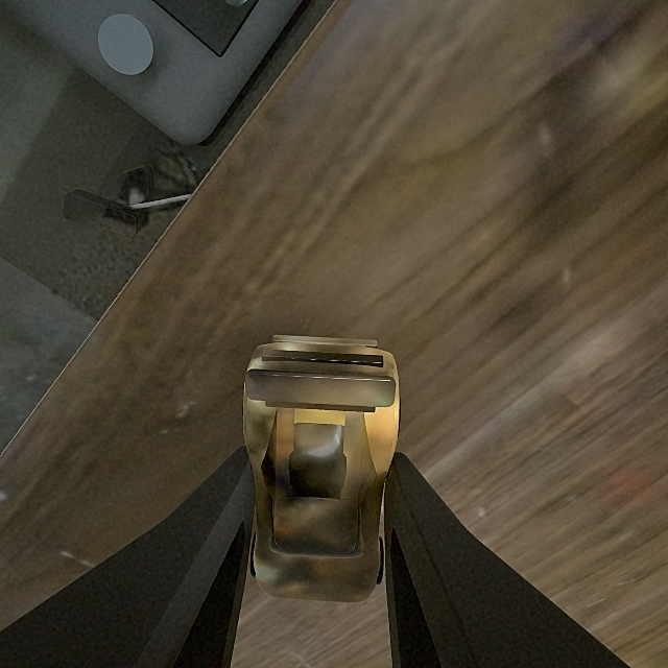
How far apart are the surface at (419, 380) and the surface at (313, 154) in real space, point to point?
0.072 meters
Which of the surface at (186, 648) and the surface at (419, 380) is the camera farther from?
the surface at (419, 380)
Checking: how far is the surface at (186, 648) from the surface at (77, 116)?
1.045 meters
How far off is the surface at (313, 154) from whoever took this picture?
0.134 meters
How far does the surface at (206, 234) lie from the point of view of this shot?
0.144 meters
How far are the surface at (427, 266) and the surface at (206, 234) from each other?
0.059 meters
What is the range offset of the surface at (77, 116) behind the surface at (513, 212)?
0.811 meters
